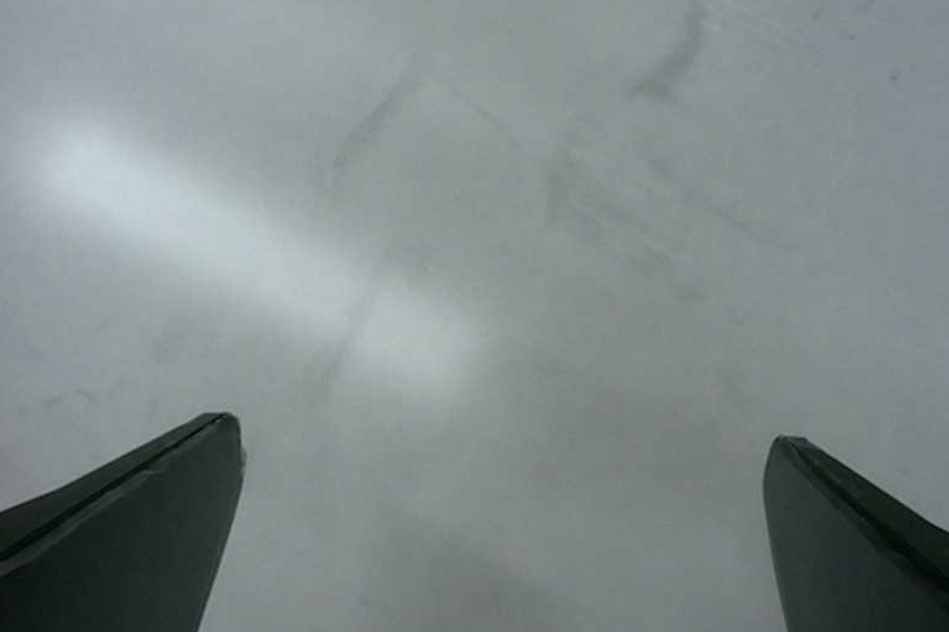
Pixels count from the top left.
What's the horizontal offset of pixel (623, 70) from the tool tip in this view (cm)? Number only. Use signs: + is left.
=> -2.8
What's the horizontal offset of pixel (350, 494) from the tool tip in this view (cm)? Number only. Use signs: + is left.
=> 4.3
Camera-to-pixel (350, 494) range (cm)? Number only.
=> 23.6
